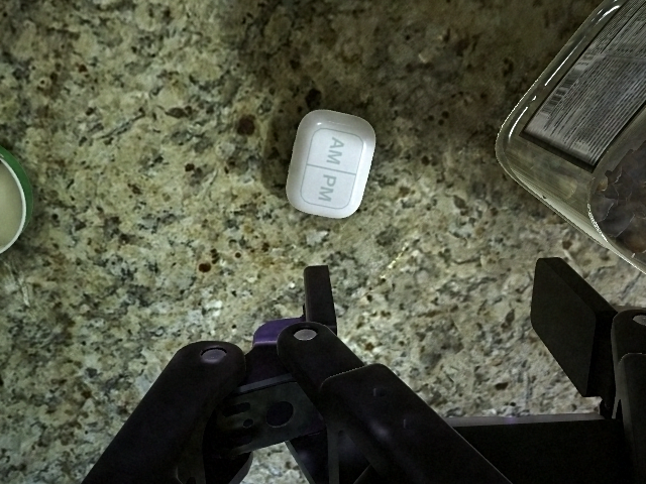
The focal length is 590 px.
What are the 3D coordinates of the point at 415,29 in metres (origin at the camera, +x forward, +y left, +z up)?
(0.323, -0.051, 0.117)

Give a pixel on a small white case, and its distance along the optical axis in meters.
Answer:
(335, 180), 0.327 meters

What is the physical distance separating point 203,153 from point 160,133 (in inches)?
1.03

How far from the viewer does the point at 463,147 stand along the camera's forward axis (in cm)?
34.7

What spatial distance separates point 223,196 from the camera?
1.147 ft

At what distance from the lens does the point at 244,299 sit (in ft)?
1.226

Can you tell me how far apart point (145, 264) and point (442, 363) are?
0.674 ft

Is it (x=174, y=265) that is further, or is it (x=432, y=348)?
(x=432, y=348)

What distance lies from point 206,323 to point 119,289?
0.190 ft

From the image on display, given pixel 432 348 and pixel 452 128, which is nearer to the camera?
pixel 452 128

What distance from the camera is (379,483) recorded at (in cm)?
8.5

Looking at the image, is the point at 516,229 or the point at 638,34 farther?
the point at 516,229

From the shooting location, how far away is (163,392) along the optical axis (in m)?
0.103

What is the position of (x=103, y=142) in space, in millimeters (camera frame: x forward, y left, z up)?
(335, 125, 57)

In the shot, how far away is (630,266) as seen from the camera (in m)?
0.380

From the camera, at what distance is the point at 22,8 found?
30.9 cm

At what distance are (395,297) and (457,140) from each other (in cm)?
10.7

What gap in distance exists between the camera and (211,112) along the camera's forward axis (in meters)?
0.332
